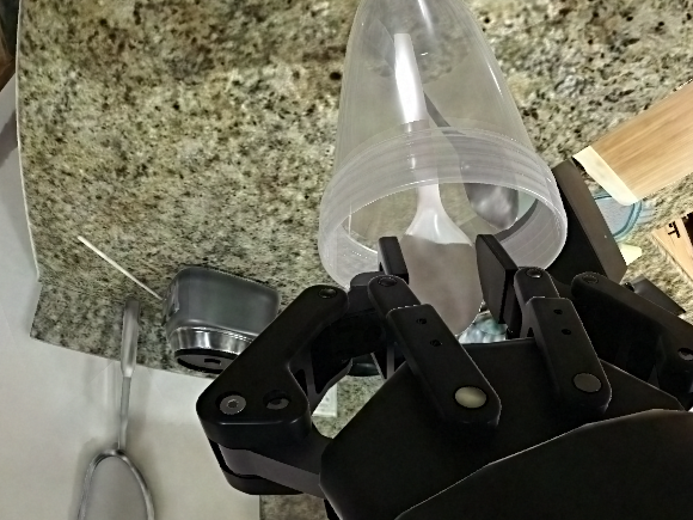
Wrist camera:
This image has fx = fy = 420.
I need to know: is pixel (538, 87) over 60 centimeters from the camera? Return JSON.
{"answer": false}
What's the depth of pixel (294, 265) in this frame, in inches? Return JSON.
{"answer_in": 22.5}
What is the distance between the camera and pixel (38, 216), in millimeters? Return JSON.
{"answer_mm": 456}
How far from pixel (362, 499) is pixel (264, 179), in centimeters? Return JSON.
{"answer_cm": 38.0}
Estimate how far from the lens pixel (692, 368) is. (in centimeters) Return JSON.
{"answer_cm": 7.5}
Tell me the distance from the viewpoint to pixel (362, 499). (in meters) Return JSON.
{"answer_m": 0.062}
